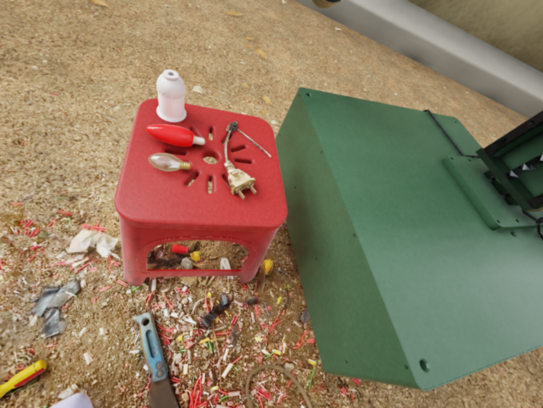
Input: Find how much deeper point x=8, y=74 is than the black tape scrap @ x=225, y=305 in this image. (Unit: millimetres)
Output: Approximately 90 mm.
Input: how far apart point x=46, y=269 and the grey scrap @ x=50, y=302
(Unit: millimetres)
Output: Approximately 59 mm.
Input: how far past the red candle bulb @ x=162, y=132 is point x=104, y=23, depth-wise
(Unit: millimetres)
Output: Approximately 501 mm.
Input: Distance of the grey scrap @ x=50, y=302 from the lens? (Unit: millimetres)
Output: Approximately 355 mm.
Input: Find the difference in distance from the camera, the off-white crumpled scrap @ x=102, y=242 versus the knife @ x=158, y=365. (Unit: millimetres)
Output: Approximately 70 mm.
Input: Please report the distance between the lens and the brown plug @ x=239, y=177. (Unit: millimetres)
Output: Approximately 284 mm.
Input: Between point x=207, y=18 and point x=130, y=401, which is further from where the shot was taken?
Output: Point x=207, y=18.
